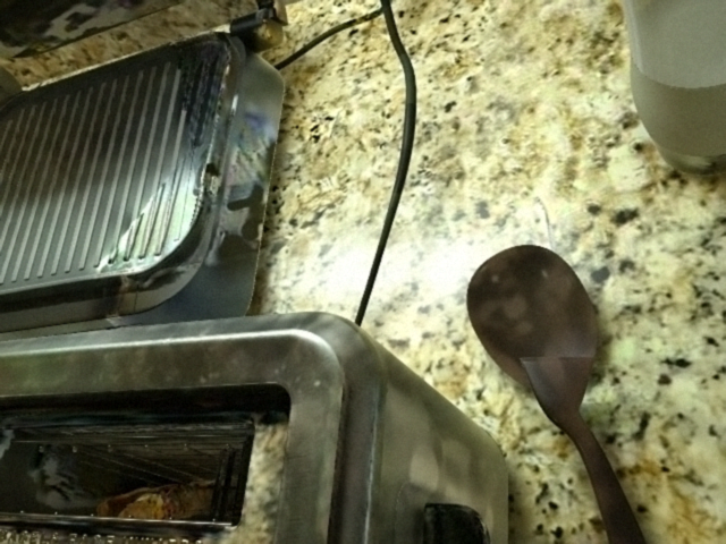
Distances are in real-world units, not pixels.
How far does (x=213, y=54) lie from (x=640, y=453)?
0.431 meters

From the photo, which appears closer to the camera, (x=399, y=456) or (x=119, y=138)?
(x=399, y=456)

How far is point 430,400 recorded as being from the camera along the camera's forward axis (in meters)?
0.296

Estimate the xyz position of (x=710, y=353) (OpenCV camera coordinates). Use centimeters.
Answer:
(19.4, 4.5, 38.4)

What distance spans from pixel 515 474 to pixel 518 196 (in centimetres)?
19.0

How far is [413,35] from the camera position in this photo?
60.1cm

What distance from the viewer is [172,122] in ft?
1.788

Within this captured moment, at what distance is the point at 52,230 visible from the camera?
1.798ft

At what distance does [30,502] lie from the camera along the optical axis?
0.348 metres

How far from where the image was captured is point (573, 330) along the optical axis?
16.42 inches

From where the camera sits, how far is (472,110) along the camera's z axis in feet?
1.755

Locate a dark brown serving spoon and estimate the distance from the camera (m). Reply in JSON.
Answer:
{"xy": [535, 317], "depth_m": 0.430}

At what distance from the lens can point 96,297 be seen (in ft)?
1.654

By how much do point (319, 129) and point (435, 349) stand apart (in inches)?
9.47

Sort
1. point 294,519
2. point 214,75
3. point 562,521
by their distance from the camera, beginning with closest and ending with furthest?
point 294,519
point 562,521
point 214,75

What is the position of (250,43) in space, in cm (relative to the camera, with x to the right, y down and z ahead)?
(-9.5, -19.2, 57.8)

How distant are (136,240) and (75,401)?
0.209 metres

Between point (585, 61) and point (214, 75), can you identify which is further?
point (214, 75)
